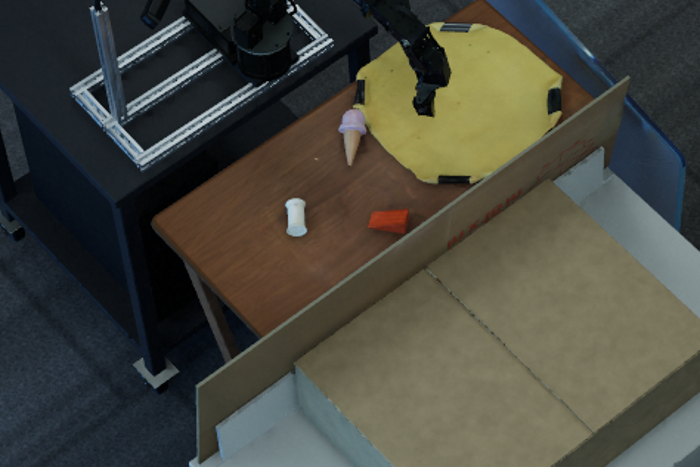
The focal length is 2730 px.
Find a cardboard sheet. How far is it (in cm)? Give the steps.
Pixel: (603, 130)
Endpoints: (196, 425), (623, 114)
Span in the image = √((623 - 196)² + (425 - 114)²) = 528 px
Real span ≈ 82.4 cm
Distance from the camera = focal length · real span / span in the image = 2730 · 82.4 / 528 = 426.0 cm
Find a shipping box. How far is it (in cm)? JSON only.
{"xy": [592, 353], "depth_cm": 400.8}
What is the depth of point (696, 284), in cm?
424.1
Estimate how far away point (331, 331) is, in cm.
402.2
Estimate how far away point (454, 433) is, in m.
3.93
